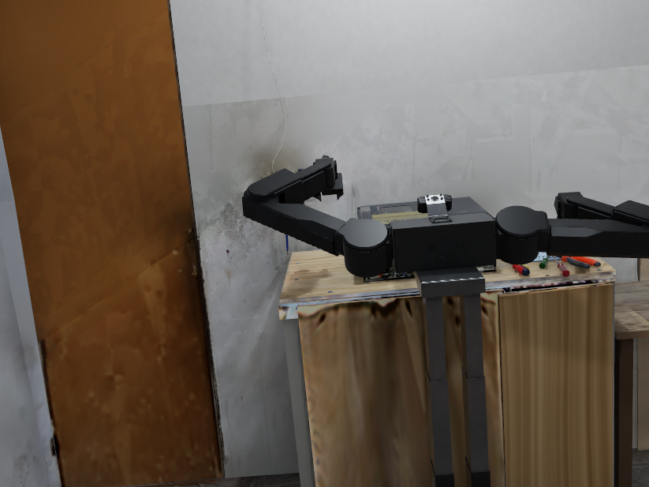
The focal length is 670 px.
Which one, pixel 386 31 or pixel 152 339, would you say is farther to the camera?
pixel 152 339

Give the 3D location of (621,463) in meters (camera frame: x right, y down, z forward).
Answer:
(1.019, 0.756, 2.282)

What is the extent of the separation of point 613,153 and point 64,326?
7.495ft

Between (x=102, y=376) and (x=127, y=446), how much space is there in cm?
33.2

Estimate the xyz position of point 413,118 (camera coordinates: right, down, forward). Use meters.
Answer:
(0.339, -0.477, 2.520)

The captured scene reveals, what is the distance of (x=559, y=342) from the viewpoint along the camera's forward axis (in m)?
2.04

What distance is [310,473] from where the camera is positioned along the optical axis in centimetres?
220.0

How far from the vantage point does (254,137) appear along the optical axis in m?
2.55

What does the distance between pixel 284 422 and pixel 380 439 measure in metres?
0.79

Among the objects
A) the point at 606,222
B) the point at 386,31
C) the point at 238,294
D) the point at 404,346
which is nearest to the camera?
the point at 606,222

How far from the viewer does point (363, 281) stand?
2.17 m

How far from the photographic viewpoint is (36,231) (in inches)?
104.23

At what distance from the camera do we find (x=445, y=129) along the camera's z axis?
252.7cm

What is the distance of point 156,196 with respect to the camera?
2.62 meters

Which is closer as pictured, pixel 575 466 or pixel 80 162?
pixel 575 466

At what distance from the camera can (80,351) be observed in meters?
2.76

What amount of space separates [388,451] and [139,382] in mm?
1179

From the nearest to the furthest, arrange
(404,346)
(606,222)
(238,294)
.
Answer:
(606,222) < (404,346) < (238,294)

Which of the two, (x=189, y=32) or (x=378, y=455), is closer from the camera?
(x=378, y=455)

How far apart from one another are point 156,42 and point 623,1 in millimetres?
1726

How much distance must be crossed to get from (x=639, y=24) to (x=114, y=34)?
1.94 meters

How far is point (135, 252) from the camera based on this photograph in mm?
2667

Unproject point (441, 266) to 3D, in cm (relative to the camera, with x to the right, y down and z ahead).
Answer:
(30.2, 5.9, 170.4)
